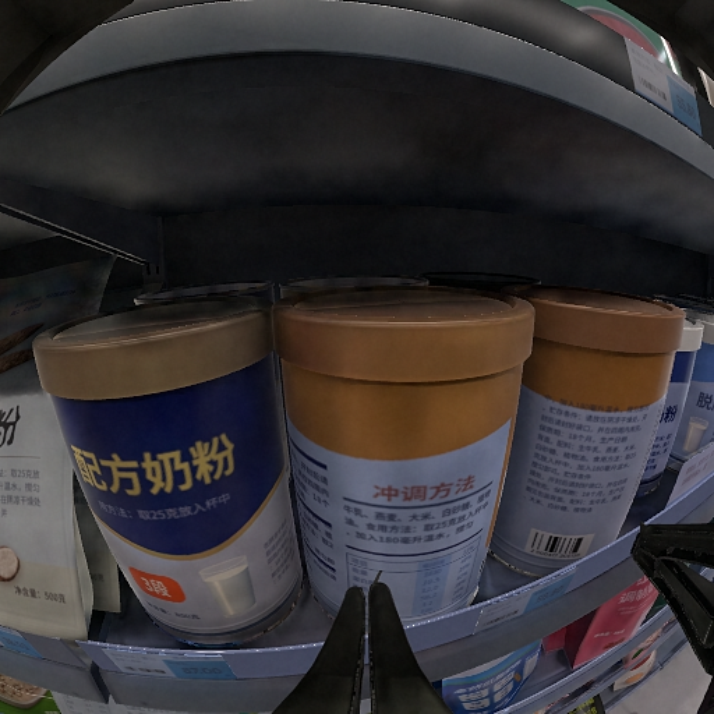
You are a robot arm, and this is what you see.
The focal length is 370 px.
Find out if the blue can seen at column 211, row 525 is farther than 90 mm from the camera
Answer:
Yes
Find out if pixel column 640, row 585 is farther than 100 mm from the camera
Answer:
Yes
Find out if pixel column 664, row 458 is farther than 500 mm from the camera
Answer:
No
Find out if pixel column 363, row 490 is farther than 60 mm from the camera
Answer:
Yes
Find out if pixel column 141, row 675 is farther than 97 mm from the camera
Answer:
Yes
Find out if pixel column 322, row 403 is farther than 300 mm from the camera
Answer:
No
